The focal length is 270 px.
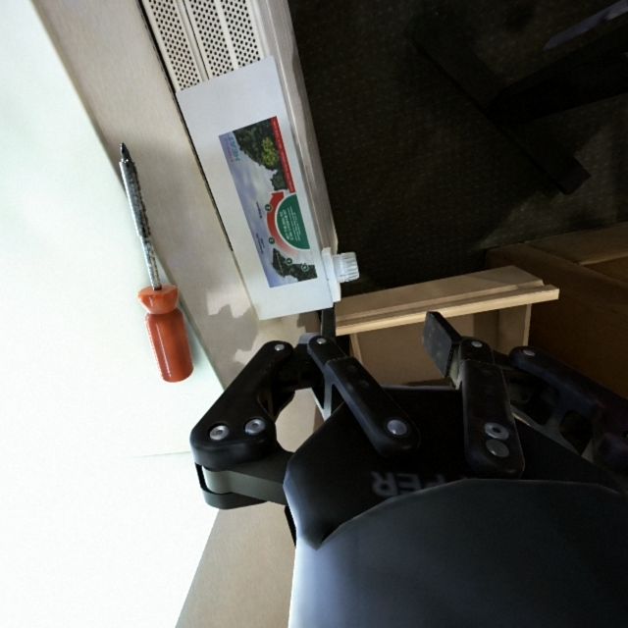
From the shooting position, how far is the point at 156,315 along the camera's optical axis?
0.22 metres

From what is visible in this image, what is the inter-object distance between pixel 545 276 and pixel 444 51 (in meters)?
0.61

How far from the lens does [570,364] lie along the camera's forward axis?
0.58 metres

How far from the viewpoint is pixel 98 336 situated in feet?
0.89

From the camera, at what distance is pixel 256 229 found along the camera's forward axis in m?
0.38

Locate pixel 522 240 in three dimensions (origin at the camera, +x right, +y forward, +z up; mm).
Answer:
(701, 921, 246)

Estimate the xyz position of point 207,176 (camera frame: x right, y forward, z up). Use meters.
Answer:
(-0.137, 0.352, 0.177)

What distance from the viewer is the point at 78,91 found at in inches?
7.17

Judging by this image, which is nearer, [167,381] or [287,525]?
[167,381]

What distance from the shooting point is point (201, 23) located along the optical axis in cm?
28.6

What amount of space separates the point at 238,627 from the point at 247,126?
0.53 meters

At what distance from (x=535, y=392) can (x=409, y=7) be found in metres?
1.01

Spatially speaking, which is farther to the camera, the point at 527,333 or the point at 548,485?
the point at 527,333

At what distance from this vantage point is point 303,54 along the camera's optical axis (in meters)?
0.75

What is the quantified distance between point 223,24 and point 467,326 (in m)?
0.65

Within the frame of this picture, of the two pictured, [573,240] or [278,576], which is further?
[573,240]

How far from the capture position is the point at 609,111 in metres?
0.75
